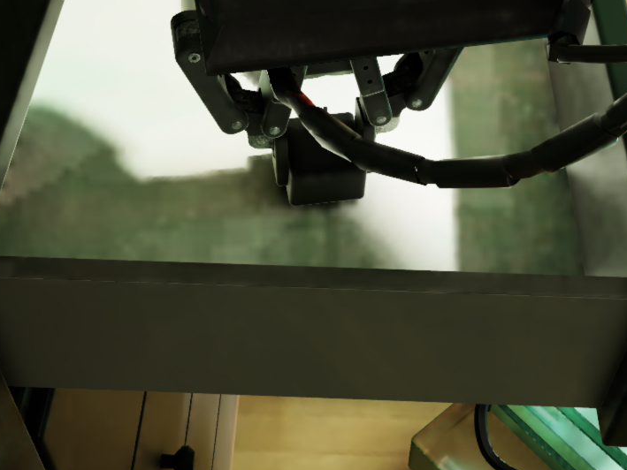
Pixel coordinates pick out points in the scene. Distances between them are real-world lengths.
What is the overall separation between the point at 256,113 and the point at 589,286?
177 mm

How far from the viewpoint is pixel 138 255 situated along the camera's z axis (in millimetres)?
485

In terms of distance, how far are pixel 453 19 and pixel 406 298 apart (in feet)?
0.379

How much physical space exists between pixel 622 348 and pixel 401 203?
145 mm

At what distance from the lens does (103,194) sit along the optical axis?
511 mm

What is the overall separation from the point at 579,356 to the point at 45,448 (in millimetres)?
254

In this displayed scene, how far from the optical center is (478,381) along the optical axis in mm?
431

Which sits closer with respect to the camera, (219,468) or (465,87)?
(465,87)

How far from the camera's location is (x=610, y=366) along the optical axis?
417 mm

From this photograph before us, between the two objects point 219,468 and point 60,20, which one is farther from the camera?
point 219,468

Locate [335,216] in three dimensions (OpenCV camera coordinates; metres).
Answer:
(0.011, -0.009, 0.502)

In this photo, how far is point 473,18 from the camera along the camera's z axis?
1.061 ft

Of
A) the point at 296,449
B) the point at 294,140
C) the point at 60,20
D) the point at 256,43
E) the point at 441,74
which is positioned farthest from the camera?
the point at 296,449

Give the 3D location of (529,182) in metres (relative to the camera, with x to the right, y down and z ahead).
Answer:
(0.115, -0.028, 0.517)

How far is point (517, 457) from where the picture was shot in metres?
0.633

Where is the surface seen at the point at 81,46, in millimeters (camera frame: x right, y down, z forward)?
(-140, -114, 587)

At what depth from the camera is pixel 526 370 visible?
42.3 centimetres

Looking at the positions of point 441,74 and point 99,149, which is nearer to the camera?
point 441,74

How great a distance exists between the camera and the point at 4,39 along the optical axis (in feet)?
1.249

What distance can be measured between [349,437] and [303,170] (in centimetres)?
108.5

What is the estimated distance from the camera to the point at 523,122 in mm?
546

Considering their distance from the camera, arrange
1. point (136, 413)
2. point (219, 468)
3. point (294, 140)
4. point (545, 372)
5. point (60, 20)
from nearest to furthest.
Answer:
1. point (545, 372)
2. point (294, 140)
3. point (60, 20)
4. point (136, 413)
5. point (219, 468)
